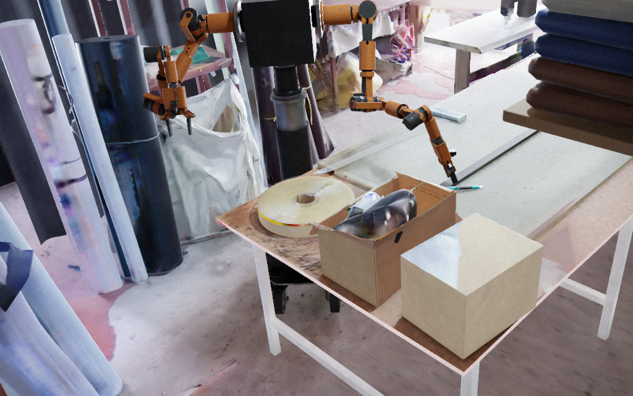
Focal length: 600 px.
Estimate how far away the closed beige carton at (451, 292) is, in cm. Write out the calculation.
Real span ≈ 42.3 cm
Edges: (411, 322), (527, 237)
Span in the image = sqrt((527 - 411)^2 + (322 - 237)^2) = 144 px
Depth = focal length * real span / span in the image = 600 * 42.3 / 144 = 176.2 cm
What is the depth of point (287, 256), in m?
2.170
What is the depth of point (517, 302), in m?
1.744
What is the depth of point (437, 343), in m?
1.738
